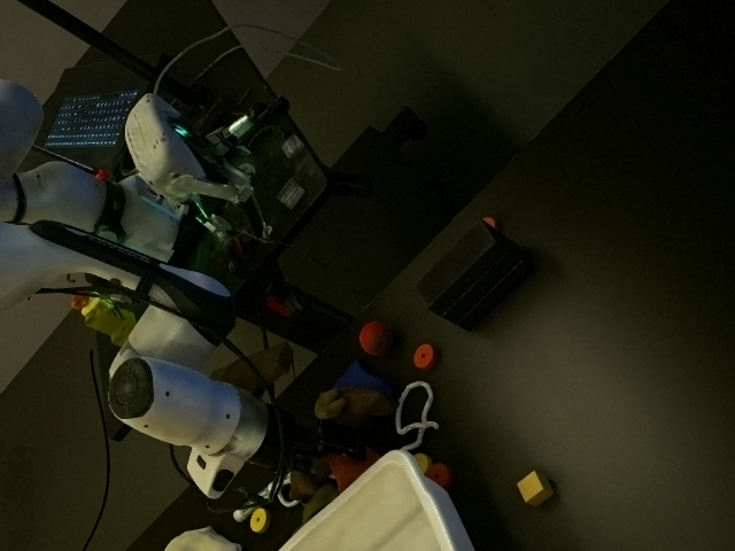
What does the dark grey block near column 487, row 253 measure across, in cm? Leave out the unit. 6
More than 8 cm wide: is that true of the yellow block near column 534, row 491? no
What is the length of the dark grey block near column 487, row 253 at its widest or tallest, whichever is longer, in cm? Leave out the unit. 13
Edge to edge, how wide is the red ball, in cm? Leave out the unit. 5
